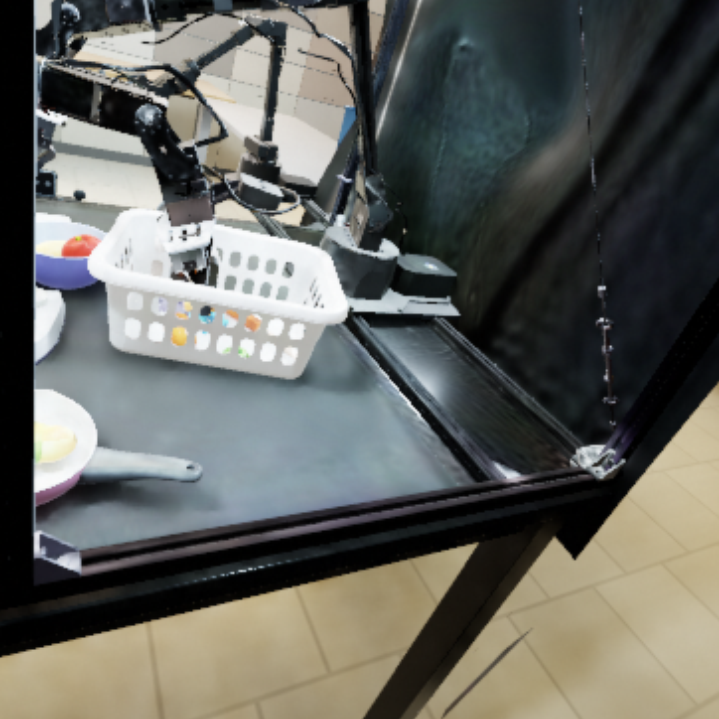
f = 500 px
camera depth of the white basket at x=287, y=322: 531 mm
farther item, the spot at x=269, y=630 vs the spot at x=414, y=461: the spot at x=269, y=630
nearer to lens (the spot at x=18, y=217 / the spot at x=308, y=322): the spot at x=18, y=217
